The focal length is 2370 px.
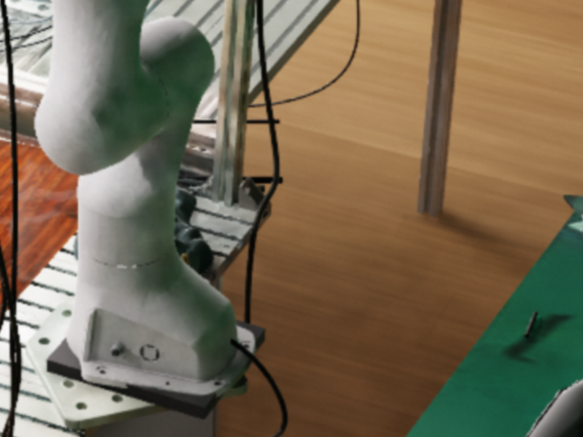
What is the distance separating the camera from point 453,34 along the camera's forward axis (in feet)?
13.88

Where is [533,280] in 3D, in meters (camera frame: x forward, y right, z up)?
(3.002, 0.305, -0.078)

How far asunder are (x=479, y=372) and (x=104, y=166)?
571 mm

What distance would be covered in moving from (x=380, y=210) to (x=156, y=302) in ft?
5.89

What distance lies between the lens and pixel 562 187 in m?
4.54

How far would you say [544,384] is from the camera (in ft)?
9.26

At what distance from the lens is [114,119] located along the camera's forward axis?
2515 mm

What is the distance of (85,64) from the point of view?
99.00 inches

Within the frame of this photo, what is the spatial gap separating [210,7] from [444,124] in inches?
40.23

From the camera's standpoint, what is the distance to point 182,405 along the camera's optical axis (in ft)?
8.83

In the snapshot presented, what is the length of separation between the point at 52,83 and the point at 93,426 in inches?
16.31

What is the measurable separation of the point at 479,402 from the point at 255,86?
2.097ft

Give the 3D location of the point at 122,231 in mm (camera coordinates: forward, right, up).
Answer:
(2644, -188, -14)

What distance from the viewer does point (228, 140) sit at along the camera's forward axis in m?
3.06

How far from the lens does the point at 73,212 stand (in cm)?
306.8

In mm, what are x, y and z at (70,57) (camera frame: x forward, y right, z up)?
(2523, -235, 171)

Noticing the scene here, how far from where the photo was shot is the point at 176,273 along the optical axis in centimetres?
271.6
